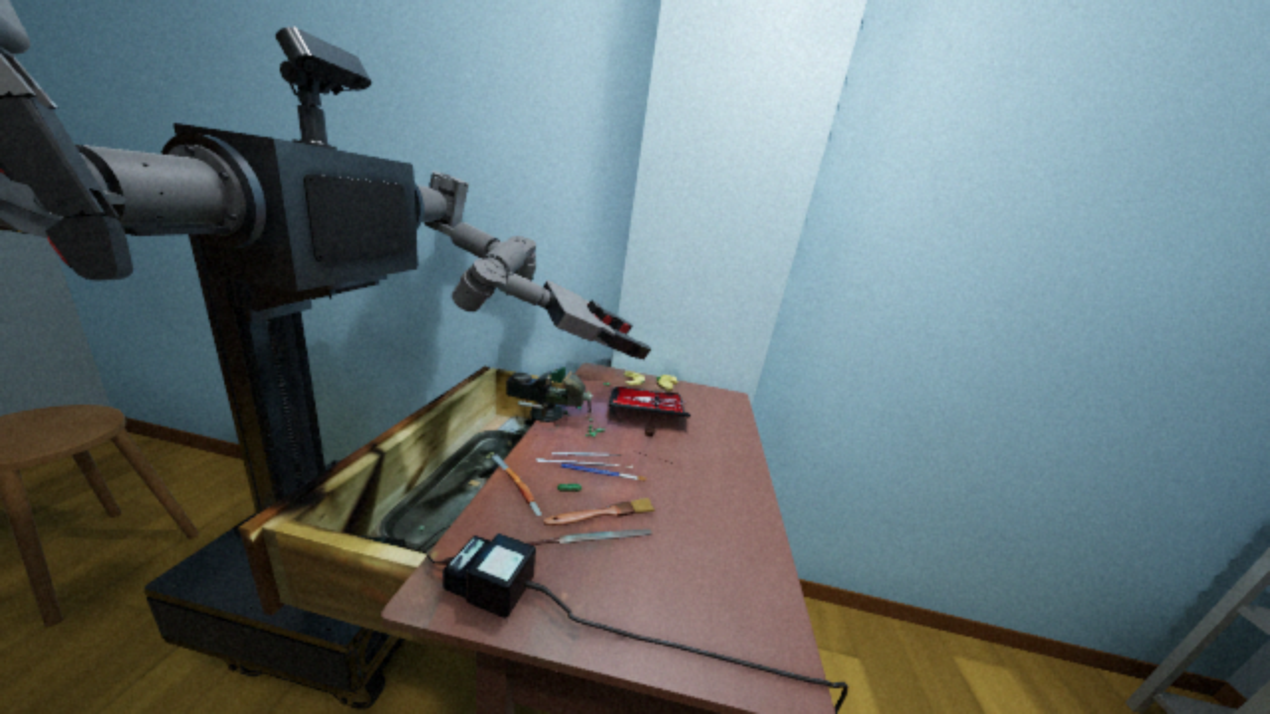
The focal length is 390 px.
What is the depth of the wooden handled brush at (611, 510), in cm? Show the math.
Real span ~ 18.4 cm
Edges: (544, 523), (650, 504)
Apparent span = sqrt((650 - 544)**2 + (523 - 504)**2) = 108 px
Depth = focal length * real span / apparent span = 390 * 18.4 / 108 = 66.4 cm
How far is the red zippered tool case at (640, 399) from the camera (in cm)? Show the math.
Real span ~ 19.6 cm
Edges: (611, 395), (682, 405)
Apparent span = sqrt((682 - 611)**2 + (405 - 395)**2) = 72 px
Depth = focal length * real span / apparent span = 390 * 19.6 / 72 = 106.2 cm
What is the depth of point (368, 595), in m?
0.607
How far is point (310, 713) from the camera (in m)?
1.048
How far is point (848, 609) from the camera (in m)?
1.588
